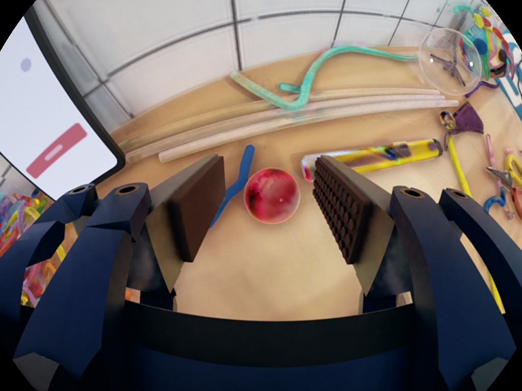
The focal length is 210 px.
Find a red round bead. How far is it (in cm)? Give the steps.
Position in the image: (265, 188)
Opposite edges: (252, 215), (292, 175)
Size in the image = √((292 − 252)² + (215 − 175)²) = 57 px
Physical size ≈ 2.7 cm
Depth = focal length × physical size / size in the image = 210 × 2.7 / 57 = 9.9 cm
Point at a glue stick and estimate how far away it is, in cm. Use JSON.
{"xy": [126, 146], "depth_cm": 12.7}
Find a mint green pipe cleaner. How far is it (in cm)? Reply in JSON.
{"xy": [255, 89], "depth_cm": 13.0}
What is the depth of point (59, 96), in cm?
6.5
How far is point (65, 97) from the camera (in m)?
0.067
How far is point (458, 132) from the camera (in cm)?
13.4
